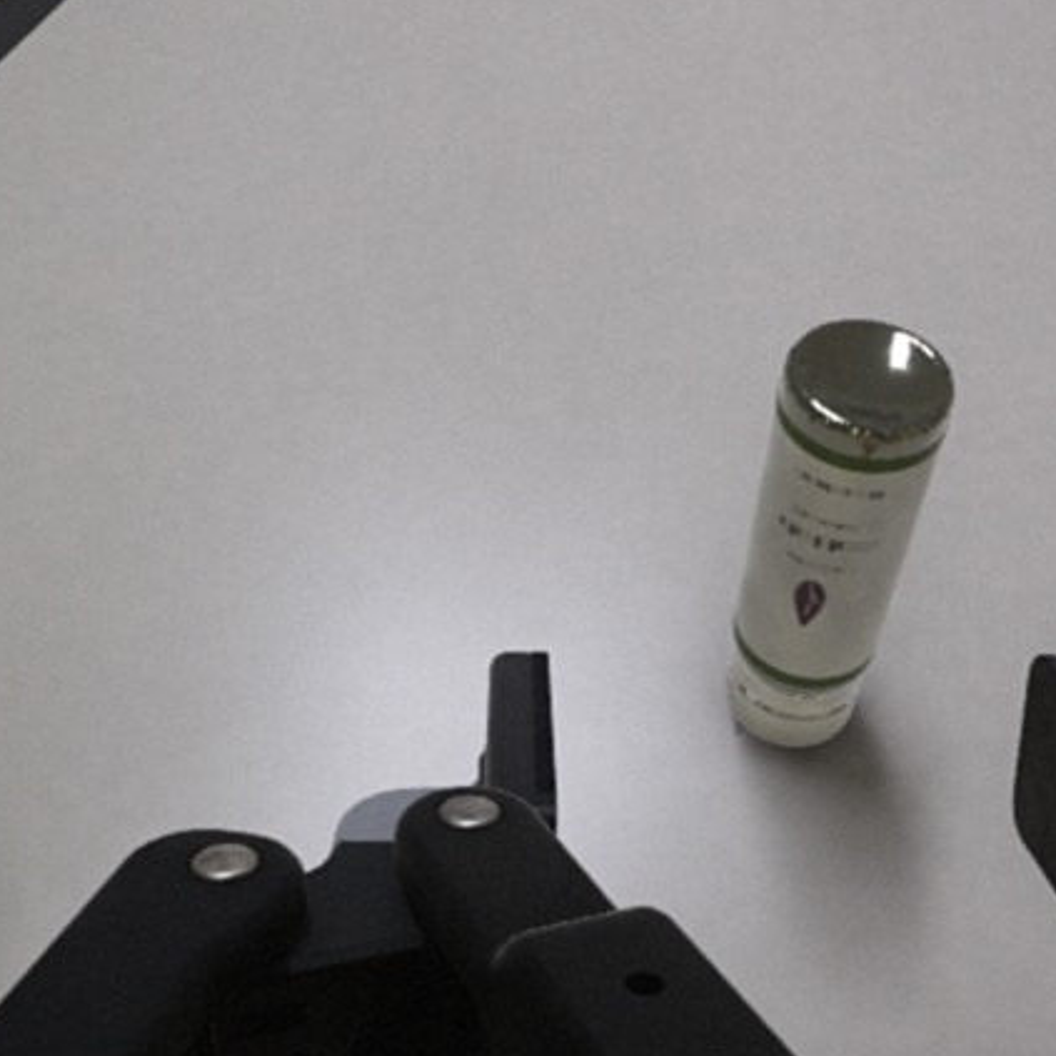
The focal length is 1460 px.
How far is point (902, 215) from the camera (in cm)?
35.4
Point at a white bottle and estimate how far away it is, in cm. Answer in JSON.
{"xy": [852, 425], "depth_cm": 19.4}
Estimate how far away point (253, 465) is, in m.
0.291
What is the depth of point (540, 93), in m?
0.384
